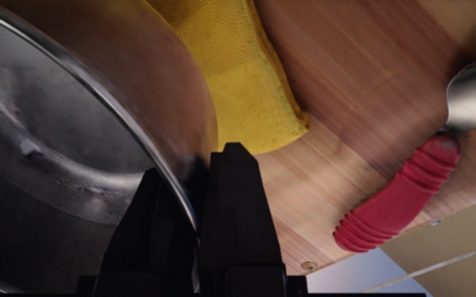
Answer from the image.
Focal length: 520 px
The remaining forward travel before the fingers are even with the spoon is 4 centimeters.
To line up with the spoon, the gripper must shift right.
